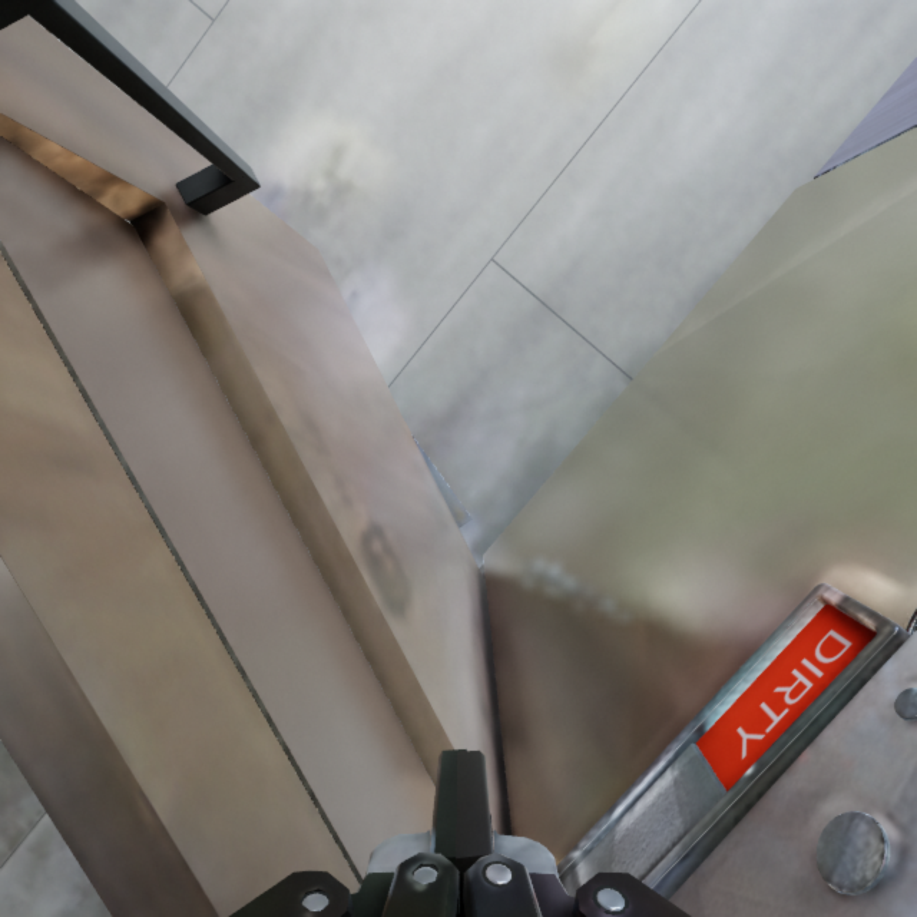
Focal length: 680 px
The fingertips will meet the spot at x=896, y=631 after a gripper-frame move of fourteen centimetres right, one centimetre up and six centimetres forward.
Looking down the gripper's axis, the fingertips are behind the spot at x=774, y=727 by eight centimetres.
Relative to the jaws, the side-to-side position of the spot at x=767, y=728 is eleven centimetres right.
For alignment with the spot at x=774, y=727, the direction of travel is right.
